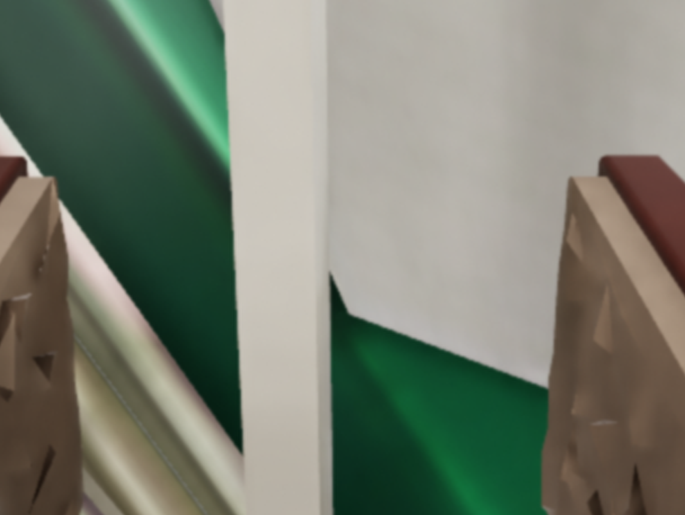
### What distance separates the long cardboard strip @ (286,215) from the camera? Answer in a sentence.
Its depth is about 43mm.

### what is distance of pixel (365,292) to the camera
Tell me briefly.
Somewhere near 204mm.

### Give the depth of pixel (509,397) relative to the camera. Tell me briefly.
About 218mm.

### camera to pixel (177,85) distance pls
Answer in a sentence.
Pixel (177,85) sits about 192mm away.

### what is distance of pixel (556,132) to the camera
Tell me briefly.
Around 193mm.

### From this vantage point, how far off is pixel (400,155)? Answer in a sentence.
I'd say 194mm.

